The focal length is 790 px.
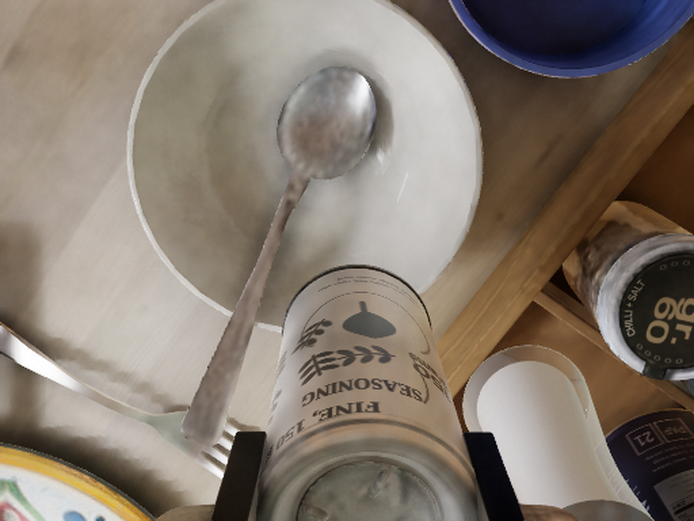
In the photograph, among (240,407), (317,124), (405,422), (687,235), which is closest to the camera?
(405,422)

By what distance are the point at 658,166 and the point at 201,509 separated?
27.5cm

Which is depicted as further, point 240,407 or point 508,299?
point 240,407

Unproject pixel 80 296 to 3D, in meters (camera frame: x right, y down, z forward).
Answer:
(-0.132, 0.018, 0.393)

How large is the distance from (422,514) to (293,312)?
9.7cm

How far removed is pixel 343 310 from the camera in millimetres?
223

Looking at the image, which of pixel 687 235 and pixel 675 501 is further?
pixel 675 501

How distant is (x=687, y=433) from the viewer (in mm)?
359

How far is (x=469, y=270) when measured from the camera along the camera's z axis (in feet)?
1.250

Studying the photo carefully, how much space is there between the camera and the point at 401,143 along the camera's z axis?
0.352 meters

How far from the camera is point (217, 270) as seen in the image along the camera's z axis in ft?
1.129

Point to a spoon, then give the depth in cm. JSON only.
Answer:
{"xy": [327, 120], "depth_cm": 35.1}

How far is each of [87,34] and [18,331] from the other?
152 mm

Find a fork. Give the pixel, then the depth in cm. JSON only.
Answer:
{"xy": [174, 422], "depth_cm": 40.2}

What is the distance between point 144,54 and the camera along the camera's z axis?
36.1 centimetres

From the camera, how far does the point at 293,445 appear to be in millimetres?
161

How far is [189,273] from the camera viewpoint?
0.335 meters

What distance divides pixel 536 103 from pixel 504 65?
22 millimetres

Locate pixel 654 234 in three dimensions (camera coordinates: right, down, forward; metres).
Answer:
(0.116, -0.010, 0.298)
